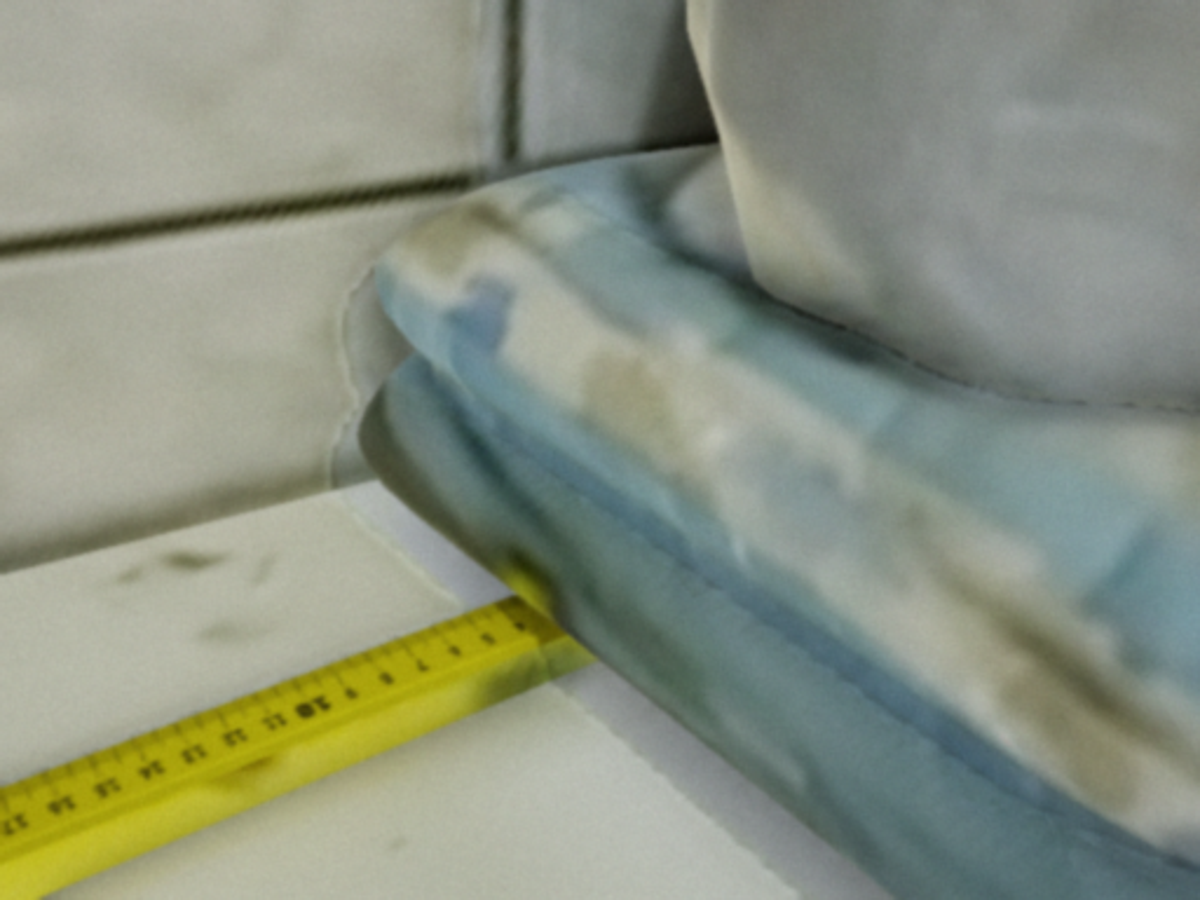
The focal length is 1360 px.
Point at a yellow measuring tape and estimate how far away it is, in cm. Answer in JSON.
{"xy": [66, 821], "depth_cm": 29.3}
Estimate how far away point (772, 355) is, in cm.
29.1
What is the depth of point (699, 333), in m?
0.301
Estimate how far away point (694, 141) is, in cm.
46.1
